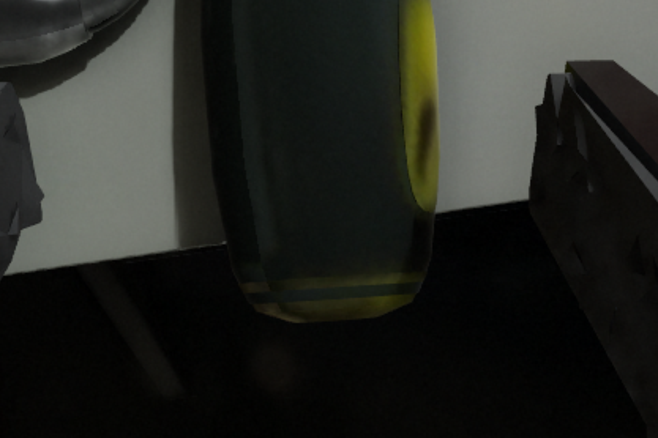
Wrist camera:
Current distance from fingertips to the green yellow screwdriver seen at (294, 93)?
0.018 m
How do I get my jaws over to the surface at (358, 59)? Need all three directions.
0.008 m right, 0.002 m up, 0.021 m forward
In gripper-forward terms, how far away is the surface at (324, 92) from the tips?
0.018 m
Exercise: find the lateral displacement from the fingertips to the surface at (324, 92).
0.004 m right
